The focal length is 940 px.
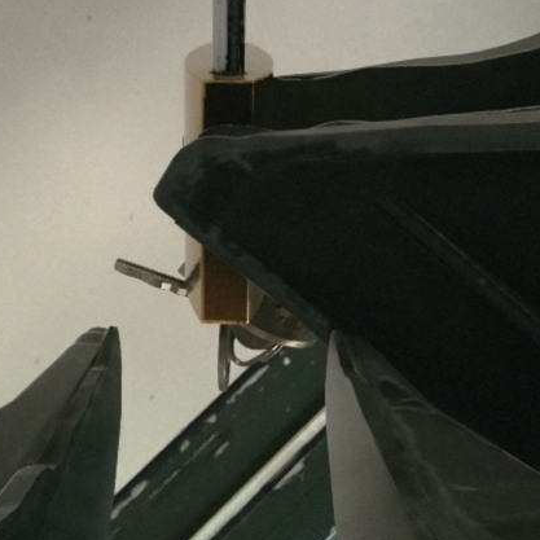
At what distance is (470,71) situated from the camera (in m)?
0.21

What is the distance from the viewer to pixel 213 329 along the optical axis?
43.9 centimetres

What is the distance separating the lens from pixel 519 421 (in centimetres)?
16.5

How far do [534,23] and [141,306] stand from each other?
0.25 meters

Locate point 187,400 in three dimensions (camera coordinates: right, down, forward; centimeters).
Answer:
(-3.9, 6.2, 44.3)

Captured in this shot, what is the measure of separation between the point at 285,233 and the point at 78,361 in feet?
0.16

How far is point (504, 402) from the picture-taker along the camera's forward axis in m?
0.17

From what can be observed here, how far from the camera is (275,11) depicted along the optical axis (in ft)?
1.33

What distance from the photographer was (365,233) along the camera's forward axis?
0.518 feet

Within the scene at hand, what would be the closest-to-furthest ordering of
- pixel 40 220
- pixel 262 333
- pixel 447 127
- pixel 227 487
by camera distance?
pixel 447 127, pixel 262 333, pixel 40 220, pixel 227 487

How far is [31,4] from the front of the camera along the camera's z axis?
0.35 meters

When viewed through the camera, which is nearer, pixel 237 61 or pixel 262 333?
pixel 237 61

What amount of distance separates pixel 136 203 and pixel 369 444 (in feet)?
1.00

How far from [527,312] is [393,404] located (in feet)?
0.17

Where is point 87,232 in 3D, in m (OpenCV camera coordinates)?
(-0.075, -0.015, 0.387)

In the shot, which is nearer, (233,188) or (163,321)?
(233,188)

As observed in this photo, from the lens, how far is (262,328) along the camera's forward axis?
7.32 inches

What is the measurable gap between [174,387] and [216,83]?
0.962 feet

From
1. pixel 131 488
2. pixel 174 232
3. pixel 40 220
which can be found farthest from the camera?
pixel 131 488

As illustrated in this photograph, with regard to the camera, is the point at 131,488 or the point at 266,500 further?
the point at 266,500

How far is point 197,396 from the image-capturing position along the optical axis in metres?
0.45

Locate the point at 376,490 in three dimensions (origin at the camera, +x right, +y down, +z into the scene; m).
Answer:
(0.011, 0.023, 0.098)
